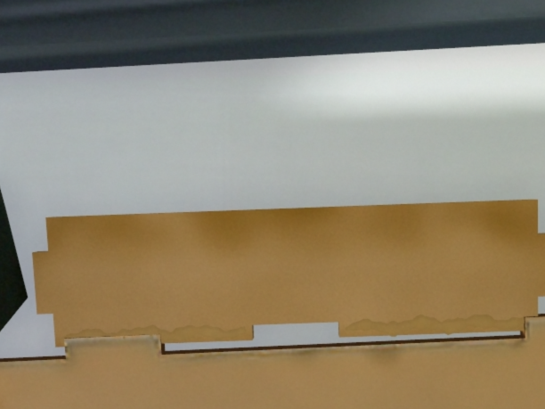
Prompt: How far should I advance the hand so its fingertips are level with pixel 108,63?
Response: roughly 1.1 cm

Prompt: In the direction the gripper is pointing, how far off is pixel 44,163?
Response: roughly 0.8 cm

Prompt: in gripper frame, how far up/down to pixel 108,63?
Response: up 2.4 cm

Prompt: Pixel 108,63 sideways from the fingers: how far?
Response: left 3.2 cm

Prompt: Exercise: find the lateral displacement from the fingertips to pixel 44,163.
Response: left 4.3 cm

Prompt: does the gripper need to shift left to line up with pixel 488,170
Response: nope

